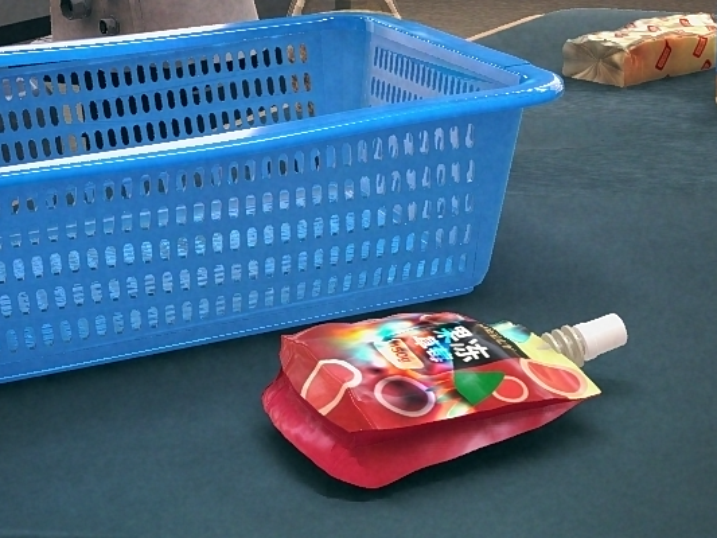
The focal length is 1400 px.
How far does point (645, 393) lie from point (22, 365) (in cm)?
26.7

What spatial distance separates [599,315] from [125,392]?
0.222 metres

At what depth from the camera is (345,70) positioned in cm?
84.7

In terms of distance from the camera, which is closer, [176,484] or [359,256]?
[176,484]

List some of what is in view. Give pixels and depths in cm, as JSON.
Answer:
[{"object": "blue basket", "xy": [145, 249], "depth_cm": 76.4}]

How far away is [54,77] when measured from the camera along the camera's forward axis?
795 mm

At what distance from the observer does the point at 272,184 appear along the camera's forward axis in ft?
2.005

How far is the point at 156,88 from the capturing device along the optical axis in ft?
2.674

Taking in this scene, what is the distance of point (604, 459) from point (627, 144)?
0.454 metres

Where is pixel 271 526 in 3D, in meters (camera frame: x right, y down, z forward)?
(-0.031, 0.090, 0.488)

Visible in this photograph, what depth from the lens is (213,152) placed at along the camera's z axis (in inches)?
22.59

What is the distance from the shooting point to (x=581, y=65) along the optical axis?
3.725 ft

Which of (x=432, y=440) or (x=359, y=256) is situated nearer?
(x=432, y=440)

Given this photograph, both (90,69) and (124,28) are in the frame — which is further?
(124,28)

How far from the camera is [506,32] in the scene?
1344 mm

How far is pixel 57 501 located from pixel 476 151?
0.253 m

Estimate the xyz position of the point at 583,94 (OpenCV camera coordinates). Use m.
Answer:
(0.174, -0.135, 1.084)

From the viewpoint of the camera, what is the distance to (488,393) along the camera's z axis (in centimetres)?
52.0
